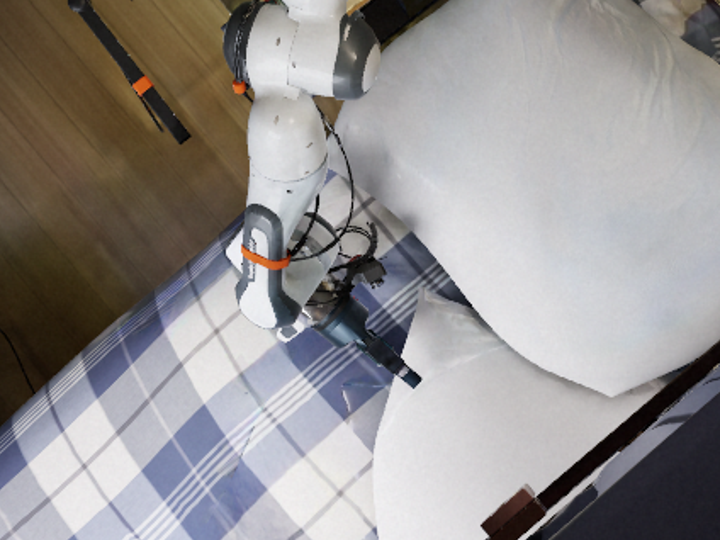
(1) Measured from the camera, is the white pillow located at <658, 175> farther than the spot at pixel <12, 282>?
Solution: No
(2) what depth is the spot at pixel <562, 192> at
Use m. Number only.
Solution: 4.5
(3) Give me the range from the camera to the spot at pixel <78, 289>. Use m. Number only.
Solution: 5.4
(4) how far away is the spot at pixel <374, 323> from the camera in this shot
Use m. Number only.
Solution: 4.7
